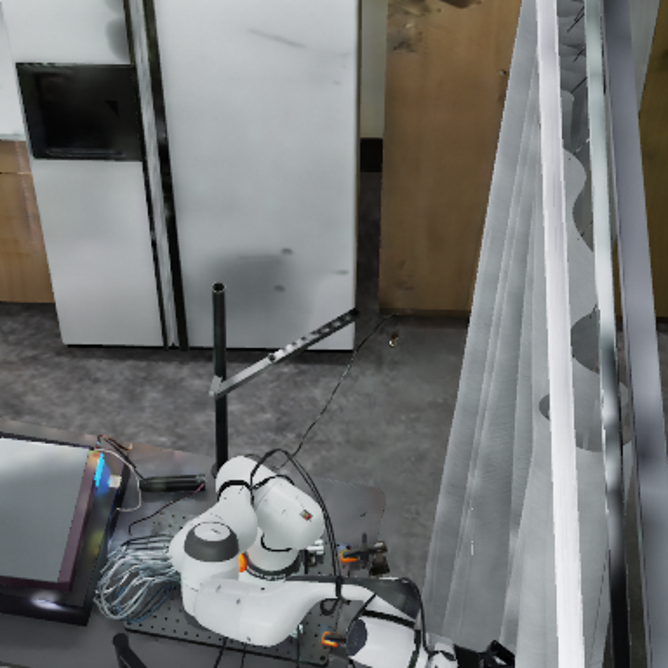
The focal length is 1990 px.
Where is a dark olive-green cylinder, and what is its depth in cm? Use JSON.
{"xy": [169, 484], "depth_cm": 451.3}
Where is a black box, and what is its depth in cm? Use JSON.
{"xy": [75, 601], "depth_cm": 426.6}
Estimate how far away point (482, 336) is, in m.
4.256
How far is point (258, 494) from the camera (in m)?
4.060
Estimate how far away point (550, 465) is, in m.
3.008
